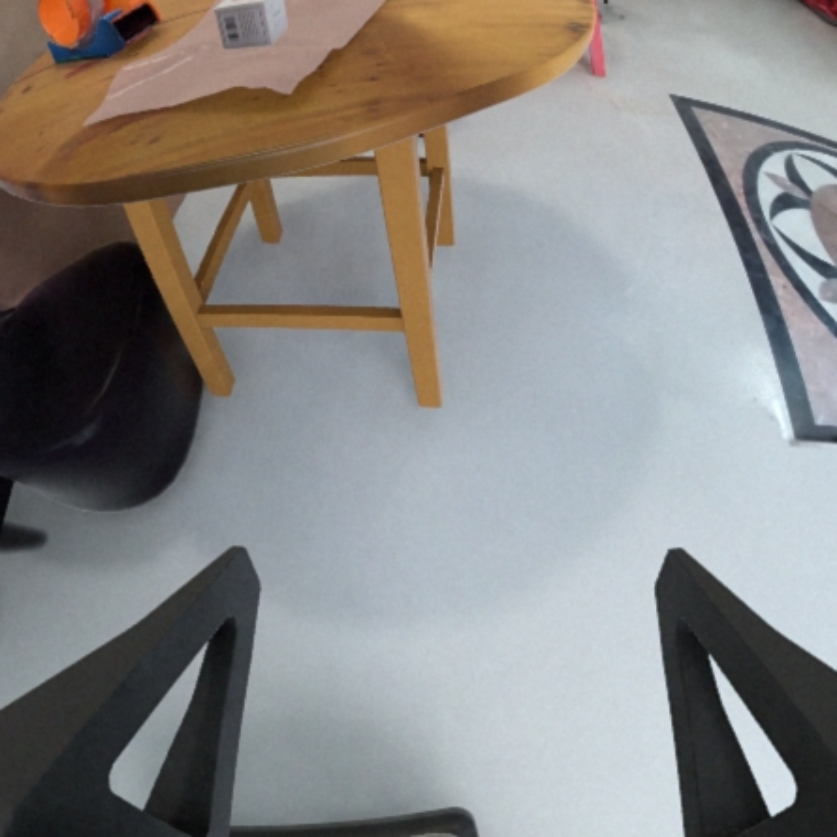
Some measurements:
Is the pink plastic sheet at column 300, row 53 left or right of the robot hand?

left

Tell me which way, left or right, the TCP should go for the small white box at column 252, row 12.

left

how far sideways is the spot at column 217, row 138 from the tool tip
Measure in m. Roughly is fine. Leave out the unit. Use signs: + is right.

-0.16

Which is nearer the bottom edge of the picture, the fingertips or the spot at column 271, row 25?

the fingertips

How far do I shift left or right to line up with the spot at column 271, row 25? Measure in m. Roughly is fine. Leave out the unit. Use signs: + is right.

-0.15

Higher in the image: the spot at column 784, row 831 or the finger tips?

the finger tips

